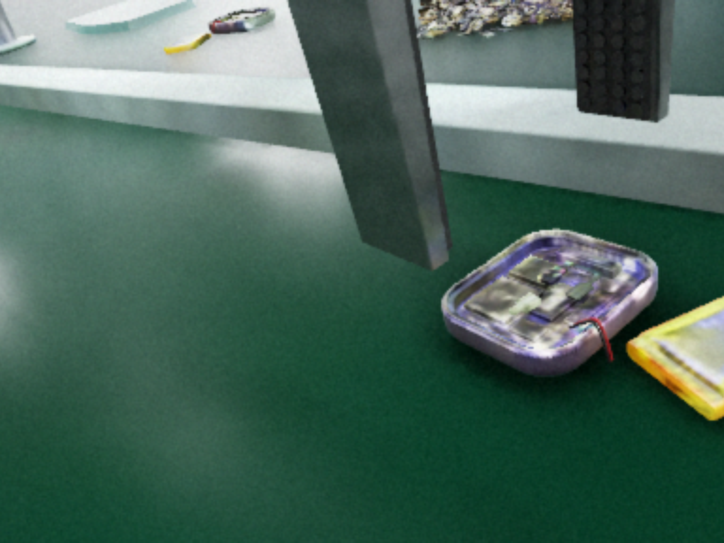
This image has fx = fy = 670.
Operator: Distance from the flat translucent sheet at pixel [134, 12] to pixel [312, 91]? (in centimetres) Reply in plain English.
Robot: Roughly 45.7 centimetres in a straight line.
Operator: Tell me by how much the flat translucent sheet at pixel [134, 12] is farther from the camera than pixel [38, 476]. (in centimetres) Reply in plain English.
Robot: 53.0 centimetres, approximately.
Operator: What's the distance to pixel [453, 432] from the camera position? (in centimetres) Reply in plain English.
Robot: 15.0 centimetres or so.
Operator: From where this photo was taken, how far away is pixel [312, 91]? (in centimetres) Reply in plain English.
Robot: The depth is 33.6 centimetres.
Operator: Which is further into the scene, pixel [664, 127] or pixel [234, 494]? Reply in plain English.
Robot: I think pixel [664, 127].
